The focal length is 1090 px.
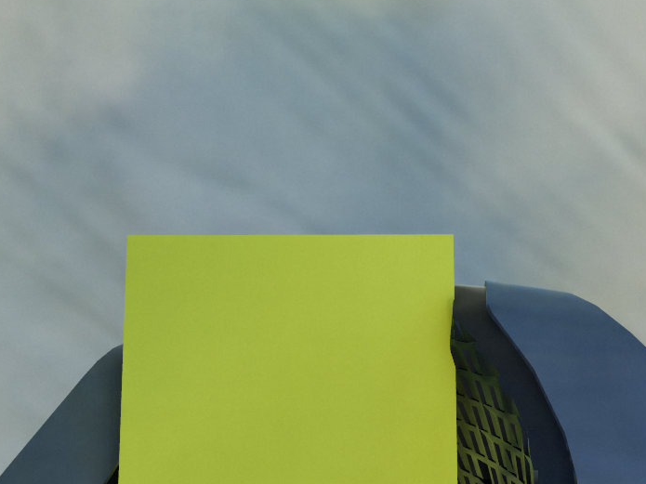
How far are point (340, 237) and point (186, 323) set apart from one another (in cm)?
1.3

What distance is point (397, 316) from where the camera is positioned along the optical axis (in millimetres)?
80

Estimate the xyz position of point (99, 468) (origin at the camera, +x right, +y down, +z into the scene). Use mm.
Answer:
(-18, 19, 90)

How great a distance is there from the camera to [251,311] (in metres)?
0.080

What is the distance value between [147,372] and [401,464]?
0.064ft

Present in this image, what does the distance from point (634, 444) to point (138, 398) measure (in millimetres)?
35

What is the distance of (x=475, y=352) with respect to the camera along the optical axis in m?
0.075

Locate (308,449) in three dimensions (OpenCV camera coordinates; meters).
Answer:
(-0.001, 0.015, 0.079)

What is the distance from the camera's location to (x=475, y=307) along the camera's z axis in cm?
7.9

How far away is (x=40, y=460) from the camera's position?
0.298ft

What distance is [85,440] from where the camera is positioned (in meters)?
0.092

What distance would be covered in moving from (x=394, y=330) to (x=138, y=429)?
0.78 inches

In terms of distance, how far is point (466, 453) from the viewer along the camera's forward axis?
0.273 feet

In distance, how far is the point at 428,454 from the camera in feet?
0.257

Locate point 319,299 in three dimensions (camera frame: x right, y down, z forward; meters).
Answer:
(0.000, 0.004, 0.080)

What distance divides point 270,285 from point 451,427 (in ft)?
0.055

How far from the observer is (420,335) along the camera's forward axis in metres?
0.080
